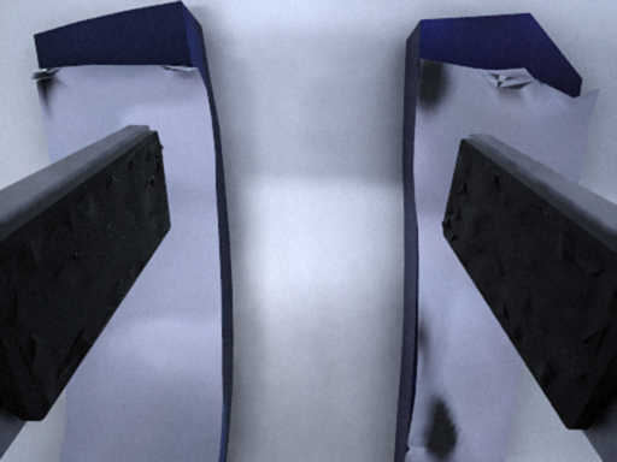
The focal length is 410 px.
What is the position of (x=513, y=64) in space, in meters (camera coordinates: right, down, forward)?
(0.063, -0.051, 0.125)

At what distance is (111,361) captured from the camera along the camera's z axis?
13.9 cm

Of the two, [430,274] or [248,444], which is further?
[248,444]

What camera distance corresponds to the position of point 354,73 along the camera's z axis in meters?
0.15

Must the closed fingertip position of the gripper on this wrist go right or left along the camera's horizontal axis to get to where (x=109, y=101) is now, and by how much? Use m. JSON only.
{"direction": "left", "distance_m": 0.063}

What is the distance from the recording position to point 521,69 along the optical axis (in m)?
0.12

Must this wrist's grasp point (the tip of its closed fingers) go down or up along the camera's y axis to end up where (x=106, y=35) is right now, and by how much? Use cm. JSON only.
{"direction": "up", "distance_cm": 5.2}

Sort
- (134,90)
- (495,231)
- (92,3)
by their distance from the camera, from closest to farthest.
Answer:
(495,231)
(134,90)
(92,3)

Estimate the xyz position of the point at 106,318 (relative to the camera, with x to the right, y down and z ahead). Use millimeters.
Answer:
(-31, 13, 62)

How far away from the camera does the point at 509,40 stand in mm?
124

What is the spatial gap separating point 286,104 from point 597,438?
0.13 m

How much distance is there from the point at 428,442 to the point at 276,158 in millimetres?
112

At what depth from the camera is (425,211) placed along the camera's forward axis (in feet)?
0.42

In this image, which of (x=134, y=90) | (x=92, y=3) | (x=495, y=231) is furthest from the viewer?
(x=92, y=3)

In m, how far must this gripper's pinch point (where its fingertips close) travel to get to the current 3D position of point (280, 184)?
0.07

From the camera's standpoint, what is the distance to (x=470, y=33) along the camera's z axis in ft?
0.41

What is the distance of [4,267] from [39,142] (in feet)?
0.47

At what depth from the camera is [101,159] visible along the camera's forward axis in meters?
0.06

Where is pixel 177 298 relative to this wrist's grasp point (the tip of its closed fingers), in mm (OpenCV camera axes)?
(-44, 33, 48)

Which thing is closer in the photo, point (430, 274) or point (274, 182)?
point (430, 274)

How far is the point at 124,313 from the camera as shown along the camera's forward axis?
0.451ft

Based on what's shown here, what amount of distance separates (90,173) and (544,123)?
0.12 meters

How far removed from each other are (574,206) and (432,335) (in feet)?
0.29

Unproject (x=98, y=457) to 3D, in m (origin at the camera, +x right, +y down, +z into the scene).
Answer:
(-0.074, 0.080, 0.145)

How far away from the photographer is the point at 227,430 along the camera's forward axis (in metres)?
0.16

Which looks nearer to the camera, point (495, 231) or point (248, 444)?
point (495, 231)

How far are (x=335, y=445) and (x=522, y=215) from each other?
14.0cm
